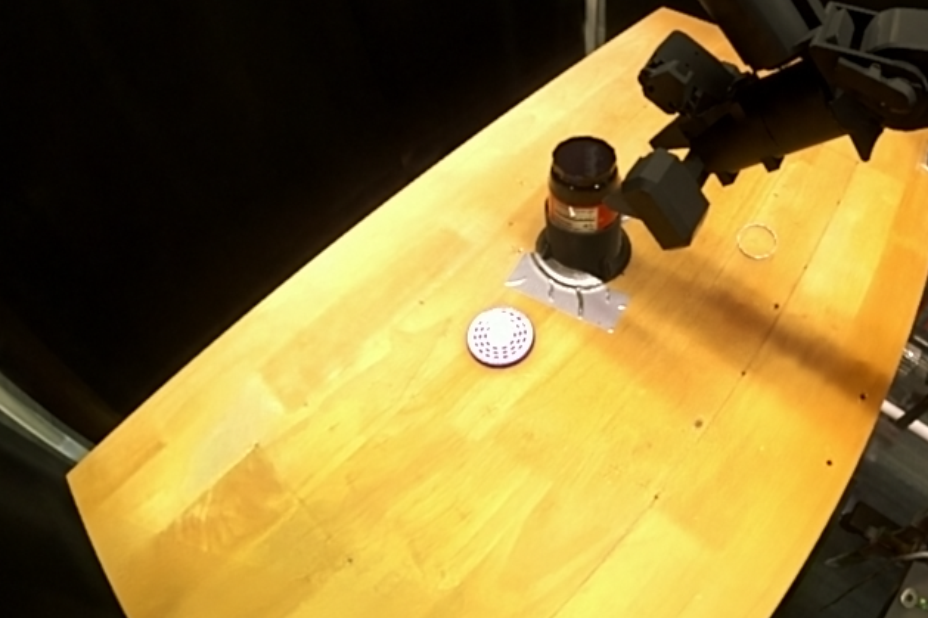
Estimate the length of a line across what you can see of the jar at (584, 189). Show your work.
Actual size ~ 9.2 cm
Edges: (584, 135), (584, 231)
Size in the image = 231 - 135 = 96 px
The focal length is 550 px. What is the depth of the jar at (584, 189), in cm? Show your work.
Distance = focal length * actual size / size in the image = 550 * 9.2 / 96 = 52.7 cm
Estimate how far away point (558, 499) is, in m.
0.419
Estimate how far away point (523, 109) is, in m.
0.765
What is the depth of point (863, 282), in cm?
51.3
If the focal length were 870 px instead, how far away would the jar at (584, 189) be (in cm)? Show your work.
Distance = focal length * actual size / size in the image = 870 * 9.2 / 96 = 83.4 cm
